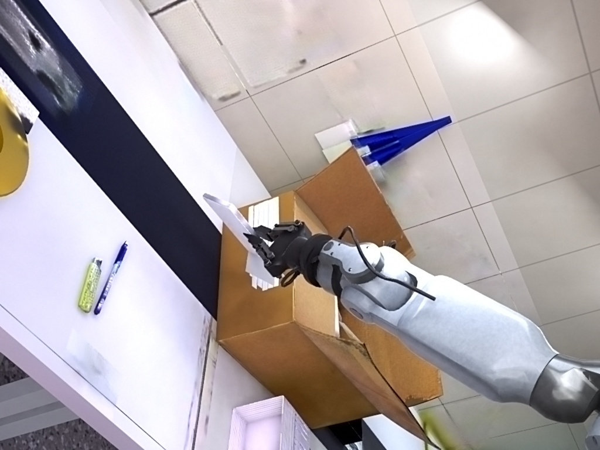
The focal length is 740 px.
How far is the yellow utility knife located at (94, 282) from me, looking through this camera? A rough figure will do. Approximately 1.0 m
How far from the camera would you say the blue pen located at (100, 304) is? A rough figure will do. Approximately 1.0 m
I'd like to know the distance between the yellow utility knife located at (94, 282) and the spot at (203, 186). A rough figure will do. Approximately 0.5 m
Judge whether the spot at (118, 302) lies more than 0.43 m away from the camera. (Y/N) Y
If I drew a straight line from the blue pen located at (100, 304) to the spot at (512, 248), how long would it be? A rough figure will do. Approximately 1.2 m
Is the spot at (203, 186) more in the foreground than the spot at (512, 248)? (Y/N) Y
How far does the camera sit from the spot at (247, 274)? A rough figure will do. Approximately 1.3 m
